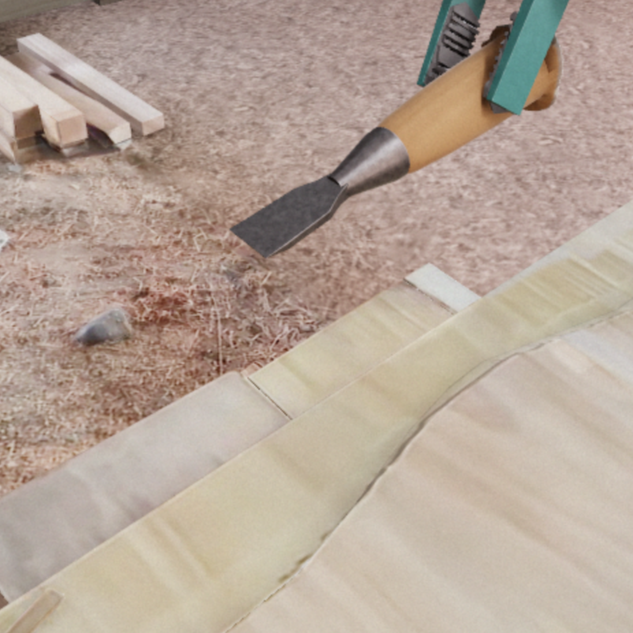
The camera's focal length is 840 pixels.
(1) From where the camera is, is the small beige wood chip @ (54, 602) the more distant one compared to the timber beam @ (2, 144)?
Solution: no
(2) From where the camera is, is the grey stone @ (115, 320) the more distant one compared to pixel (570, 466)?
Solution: yes
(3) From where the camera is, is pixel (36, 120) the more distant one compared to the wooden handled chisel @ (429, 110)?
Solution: yes
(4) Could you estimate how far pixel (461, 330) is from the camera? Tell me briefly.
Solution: Looks like 43.7 centimetres.
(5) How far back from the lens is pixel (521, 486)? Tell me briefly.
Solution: 35.6 centimetres from the camera.
